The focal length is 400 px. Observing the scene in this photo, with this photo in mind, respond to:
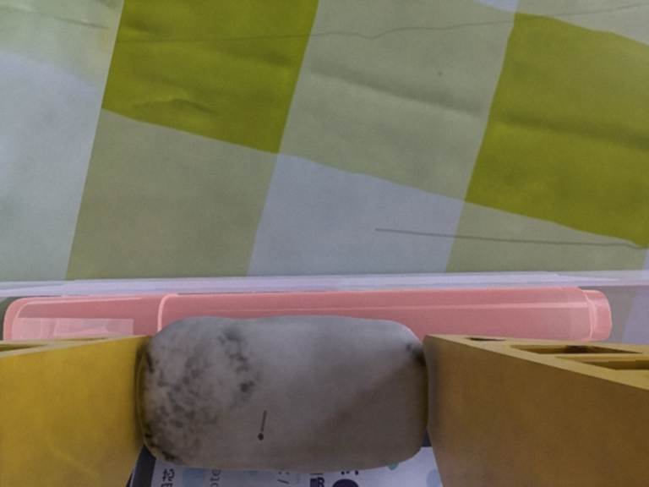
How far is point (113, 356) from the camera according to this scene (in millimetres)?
61

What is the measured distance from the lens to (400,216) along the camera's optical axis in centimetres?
11.5

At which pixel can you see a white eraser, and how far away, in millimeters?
(295, 394), 65 millimeters

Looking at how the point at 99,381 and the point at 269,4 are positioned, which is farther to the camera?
the point at 269,4

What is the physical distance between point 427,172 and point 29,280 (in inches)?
4.26

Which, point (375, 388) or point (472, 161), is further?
point (472, 161)

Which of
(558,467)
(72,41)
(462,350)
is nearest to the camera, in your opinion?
(558,467)

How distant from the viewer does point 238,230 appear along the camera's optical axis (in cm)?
11.5

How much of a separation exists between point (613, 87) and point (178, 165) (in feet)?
0.406

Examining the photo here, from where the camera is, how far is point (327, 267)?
115mm

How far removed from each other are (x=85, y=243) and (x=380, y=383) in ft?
0.313

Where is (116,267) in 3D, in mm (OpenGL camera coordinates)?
(-60, -7, -116)

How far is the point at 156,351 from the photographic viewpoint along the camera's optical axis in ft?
0.215

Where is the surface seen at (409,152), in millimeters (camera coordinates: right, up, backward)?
(24, 26, -114)

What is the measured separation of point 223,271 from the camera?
11.5cm

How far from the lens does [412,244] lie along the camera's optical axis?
0.115 meters

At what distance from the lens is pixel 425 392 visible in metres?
0.067

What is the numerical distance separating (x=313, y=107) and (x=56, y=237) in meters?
0.076
